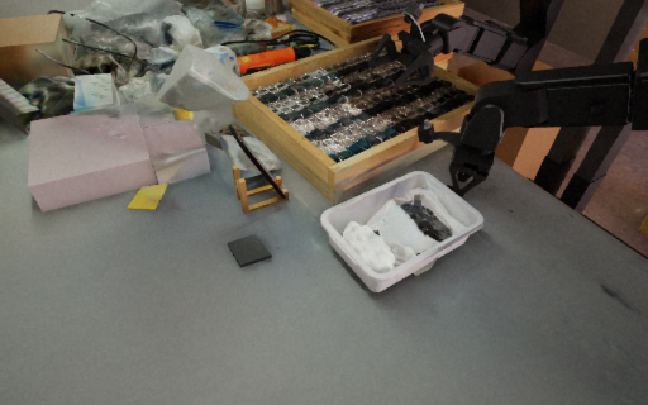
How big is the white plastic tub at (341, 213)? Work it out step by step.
Actual size: about 23.3 cm
Opposite edges: (341, 257), (454, 192)
Size in pixels = sqrt((454 - 341)^2 + (257 - 192)^2) = 130 px
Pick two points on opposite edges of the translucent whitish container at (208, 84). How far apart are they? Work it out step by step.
Actual size: about 12.0 cm
Opposite edges: (193, 111), (221, 63)
Size in pixels = sqrt((221 - 193)^2 + (111 - 63)^2) = 56 px
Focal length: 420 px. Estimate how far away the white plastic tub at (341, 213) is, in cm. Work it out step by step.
Depth = focal length * actual size / size in pixels = 420 * 23.3 / 130 = 75.3 cm
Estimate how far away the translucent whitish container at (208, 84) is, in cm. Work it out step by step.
Depth = focal length * actual size / size in pixels = 420 * 12.0 / 56 = 90.0 cm
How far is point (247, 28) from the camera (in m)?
1.28
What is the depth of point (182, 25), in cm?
110.6
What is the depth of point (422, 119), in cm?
90.5
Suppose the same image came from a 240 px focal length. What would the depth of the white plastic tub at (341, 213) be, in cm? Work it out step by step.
Depth = focal length * actual size / size in pixels = 240 * 23.3 / 130 = 43.0 cm
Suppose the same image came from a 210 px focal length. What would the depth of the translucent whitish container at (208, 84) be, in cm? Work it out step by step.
Depth = focal length * actual size / size in pixels = 210 * 12.0 / 56 = 45.0 cm
